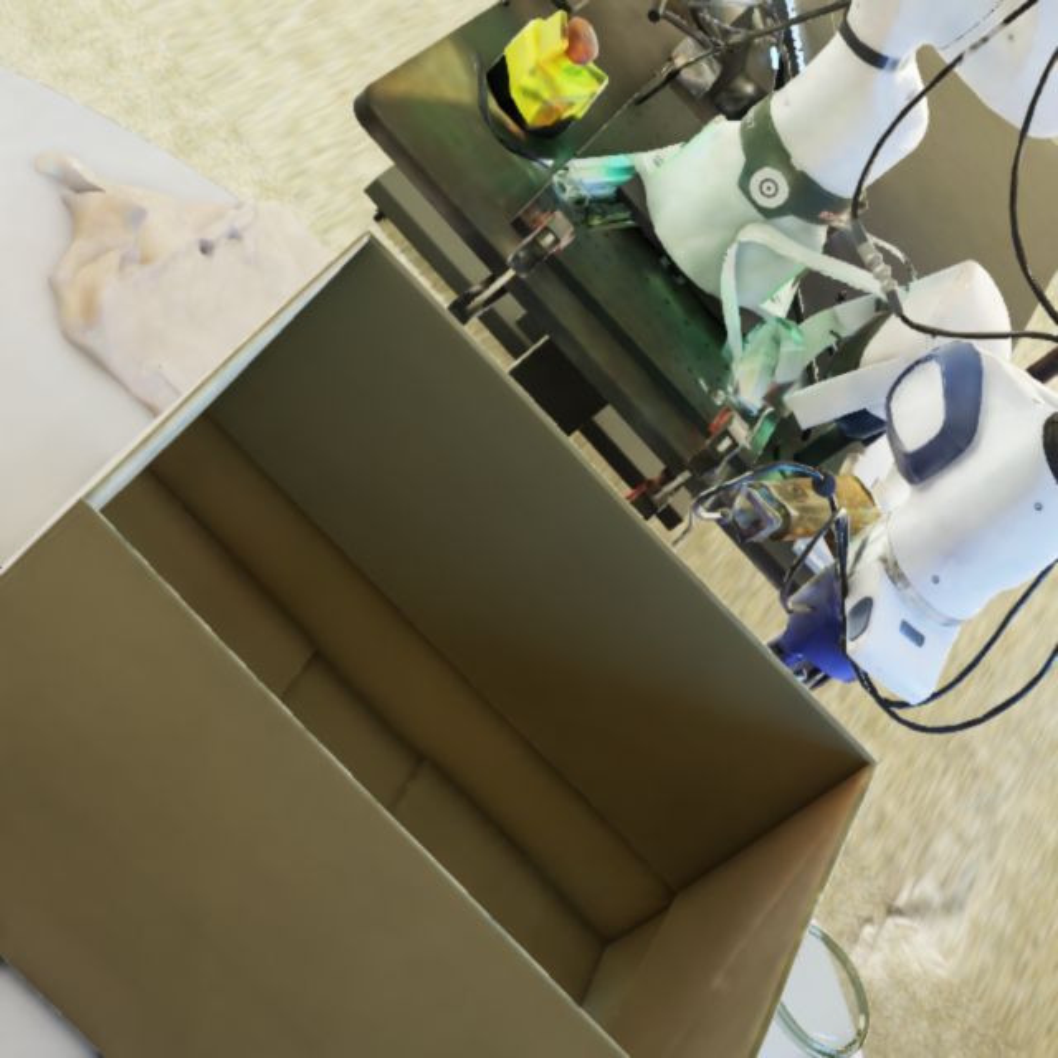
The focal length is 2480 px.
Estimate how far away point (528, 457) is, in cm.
151.4
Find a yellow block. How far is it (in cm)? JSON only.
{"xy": [526, 85], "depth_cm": 212.8}
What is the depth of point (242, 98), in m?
3.255
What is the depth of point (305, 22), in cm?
345.9
